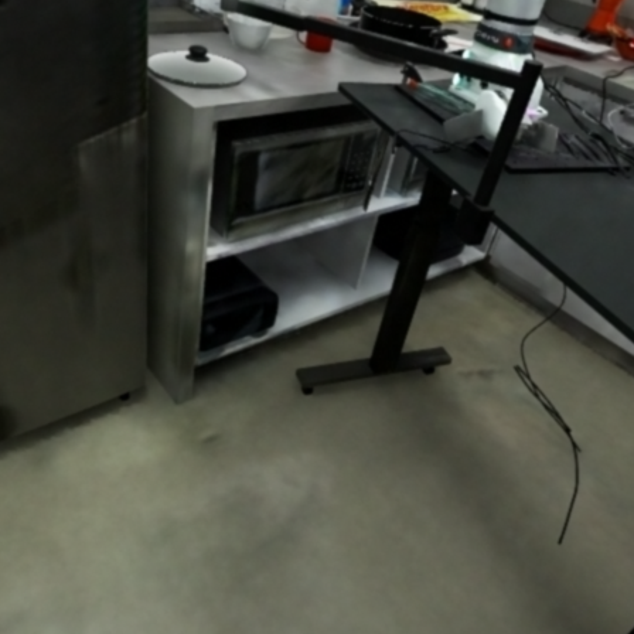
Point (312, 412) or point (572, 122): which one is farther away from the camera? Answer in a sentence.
That's point (312, 412).
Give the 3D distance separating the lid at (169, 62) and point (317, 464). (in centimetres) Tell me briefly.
113 cm
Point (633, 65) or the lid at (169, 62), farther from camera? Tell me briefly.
Point (633, 65), I'd say.
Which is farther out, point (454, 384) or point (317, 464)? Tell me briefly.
point (454, 384)
